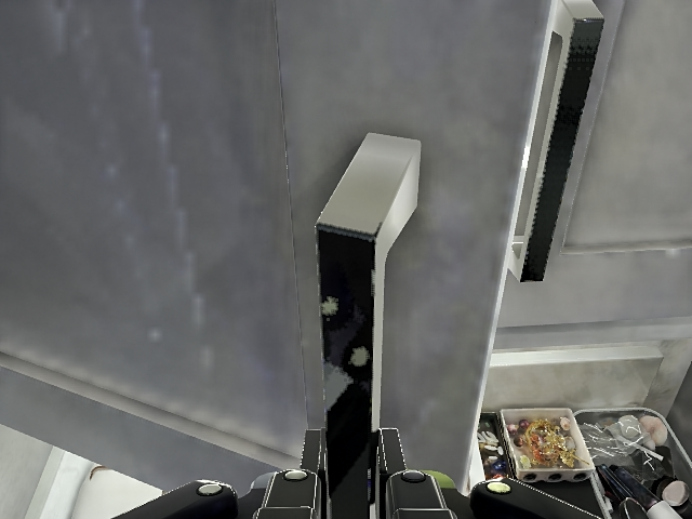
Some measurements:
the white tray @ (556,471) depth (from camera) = 81.0 cm
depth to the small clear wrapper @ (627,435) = 88.6 cm
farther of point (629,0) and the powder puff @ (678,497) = the powder puff @ (678,497)
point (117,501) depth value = 76.2 cm
